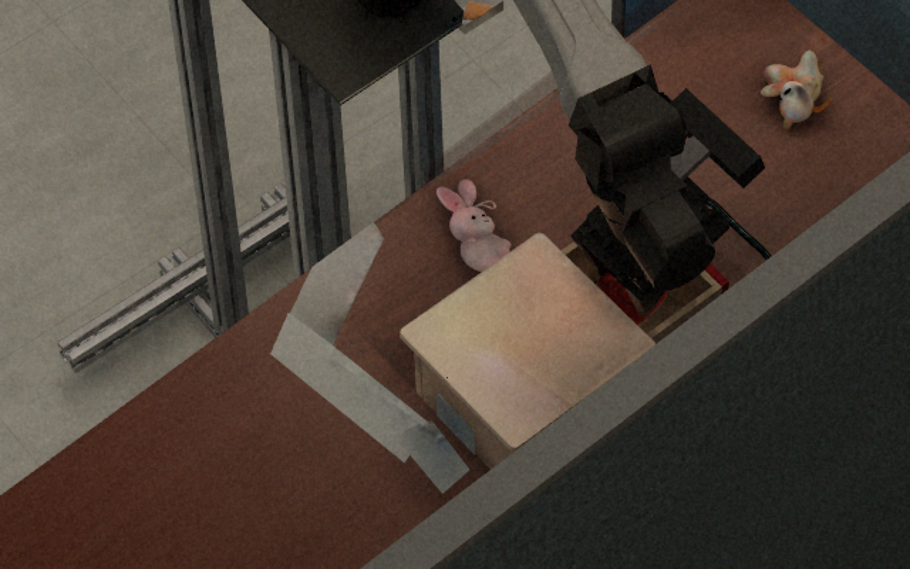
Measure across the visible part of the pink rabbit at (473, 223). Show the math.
Physical span ~ 3.6 cm
Edges: (452, 232), (490, 217)
Span in the image = sqrt((490 - 452)**2 + (232 - 217)**2) = 41 px
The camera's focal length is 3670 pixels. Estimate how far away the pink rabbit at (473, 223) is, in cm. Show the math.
Depth = focal length * physical span / span in the image = 3670 * 3.6 / 41 = 322.2 cm
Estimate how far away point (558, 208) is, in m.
3.23
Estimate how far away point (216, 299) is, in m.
3.97
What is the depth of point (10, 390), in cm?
401.3
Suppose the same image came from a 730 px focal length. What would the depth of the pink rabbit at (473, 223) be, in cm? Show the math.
Depth = focal length * physical span / span in the image = 730 * 3.6 / 41 = 64.1 cm
